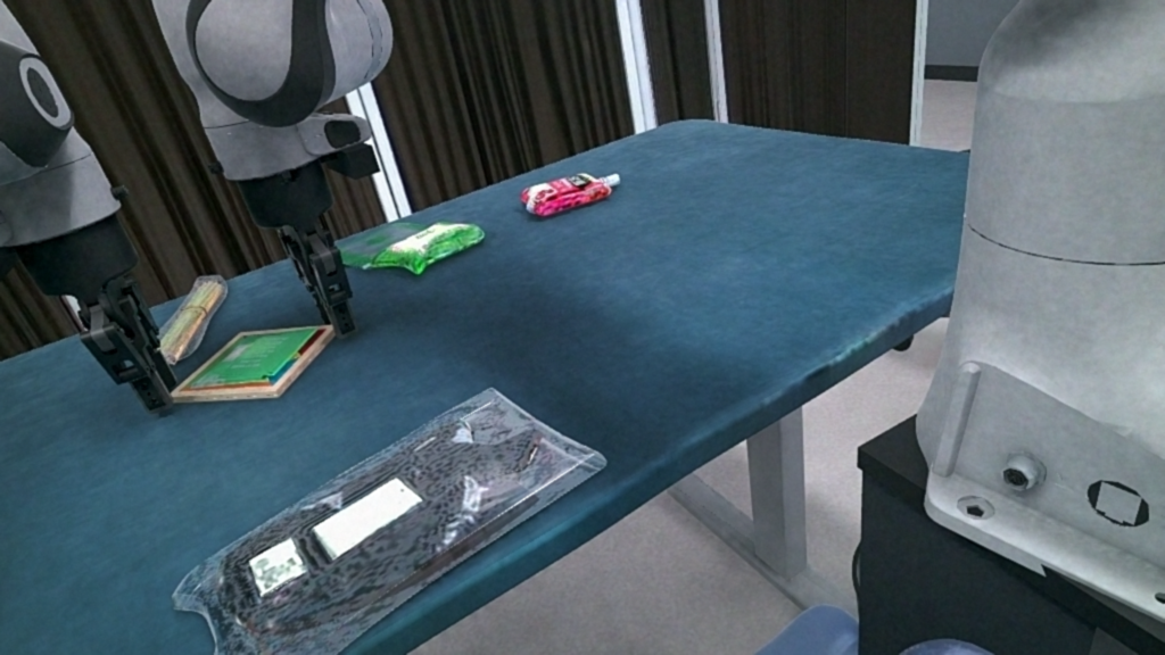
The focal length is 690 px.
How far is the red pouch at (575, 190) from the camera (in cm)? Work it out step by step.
Physical size ≈ 10.9 cm
Edges: (526, 204), (606, 182)
Size in the image = √((606 - 526)² + (204 - 182)²) = 83 px
Depth = focal length × physical size / size in the image = 690 × 10.9 / 83 = 90.6 cm
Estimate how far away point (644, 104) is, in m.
1.415
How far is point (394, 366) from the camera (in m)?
0.626
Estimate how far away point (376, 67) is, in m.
0.572
